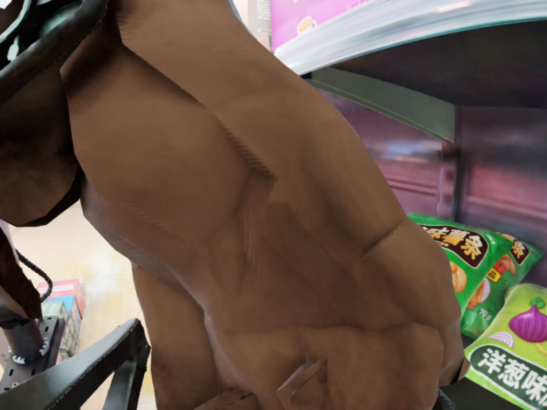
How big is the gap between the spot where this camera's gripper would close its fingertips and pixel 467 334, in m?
0.240

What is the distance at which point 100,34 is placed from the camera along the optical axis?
38 mm

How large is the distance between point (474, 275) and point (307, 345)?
0.860ft

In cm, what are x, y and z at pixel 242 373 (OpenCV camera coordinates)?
(-0.7, 4.0, 5.8)

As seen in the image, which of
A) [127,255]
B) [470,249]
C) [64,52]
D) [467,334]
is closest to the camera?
[64,52]

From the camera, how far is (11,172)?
4.3 cm

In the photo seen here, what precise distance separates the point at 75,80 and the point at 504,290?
14.20 inches

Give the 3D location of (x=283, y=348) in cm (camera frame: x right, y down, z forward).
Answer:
(0.2, 2.8, 5.0)

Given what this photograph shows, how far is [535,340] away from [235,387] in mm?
209

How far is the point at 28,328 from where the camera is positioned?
25.9 cm

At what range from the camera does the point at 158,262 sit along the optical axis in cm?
6.5

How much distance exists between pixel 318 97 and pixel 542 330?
0.776 feet

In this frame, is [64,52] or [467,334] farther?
[467,334]

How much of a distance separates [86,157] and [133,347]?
0.070m

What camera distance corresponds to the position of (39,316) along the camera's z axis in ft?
0.226

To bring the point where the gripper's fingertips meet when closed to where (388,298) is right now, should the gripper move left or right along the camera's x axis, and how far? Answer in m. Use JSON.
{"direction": "right", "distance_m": 0.021}

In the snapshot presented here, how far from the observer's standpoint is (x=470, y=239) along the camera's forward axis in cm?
24.2

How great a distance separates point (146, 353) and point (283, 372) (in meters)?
0.064

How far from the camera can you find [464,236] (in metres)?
0.250

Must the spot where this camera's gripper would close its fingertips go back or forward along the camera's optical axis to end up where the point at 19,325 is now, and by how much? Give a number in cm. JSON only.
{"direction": "forward", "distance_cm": 15.4}

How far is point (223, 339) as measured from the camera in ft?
0.184

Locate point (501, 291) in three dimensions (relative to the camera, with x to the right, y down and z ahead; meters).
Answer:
(0.252, 0.095, 0.229)

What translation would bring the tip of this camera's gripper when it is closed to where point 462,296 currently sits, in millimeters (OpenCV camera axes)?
(181, 38, 120)

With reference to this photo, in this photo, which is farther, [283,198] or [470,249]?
[470,249]

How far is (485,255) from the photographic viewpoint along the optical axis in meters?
0.235

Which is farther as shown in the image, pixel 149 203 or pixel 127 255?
pixel 127 255

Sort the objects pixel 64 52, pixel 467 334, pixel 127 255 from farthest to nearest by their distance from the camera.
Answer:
pixel 467 334, pixel 127 255, pixel 64 52
